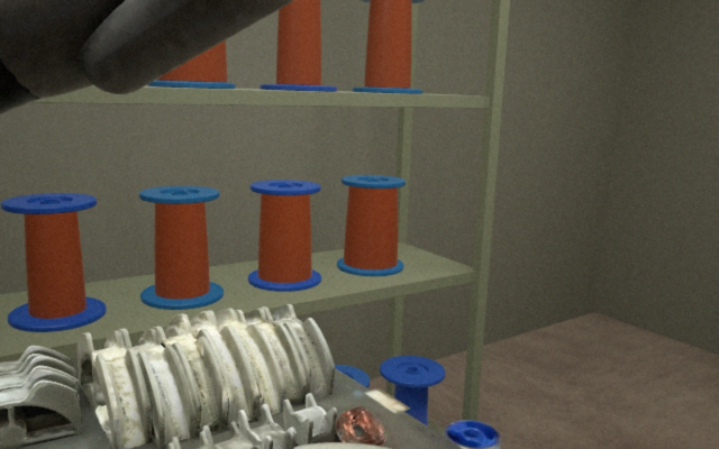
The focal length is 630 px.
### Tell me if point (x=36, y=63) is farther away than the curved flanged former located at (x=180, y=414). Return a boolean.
false

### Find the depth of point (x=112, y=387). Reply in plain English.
As far as I can tell, point (x=112, y=387) is 60.1 centimetres from the camera.

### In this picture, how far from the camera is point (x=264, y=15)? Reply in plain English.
In camera coordinates, point (x=264, y=15) has a depth of 24.6 centimetres.

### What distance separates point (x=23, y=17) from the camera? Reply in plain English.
The camera is separated from point (x=23, y=17) by 24.8 centimetres.

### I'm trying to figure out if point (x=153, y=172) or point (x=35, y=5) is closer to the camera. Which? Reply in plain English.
In the depth comparison of point (x=153, y=172) and point (x=35, y=5), the closer one is point (x=35, y=5).

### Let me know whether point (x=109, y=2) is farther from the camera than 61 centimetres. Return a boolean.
false

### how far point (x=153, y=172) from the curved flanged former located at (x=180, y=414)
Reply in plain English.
A string stretched from point (x=153, y=172) to the curved flanged former located at (x=180, y=414) would measure 158.2 centimetres.

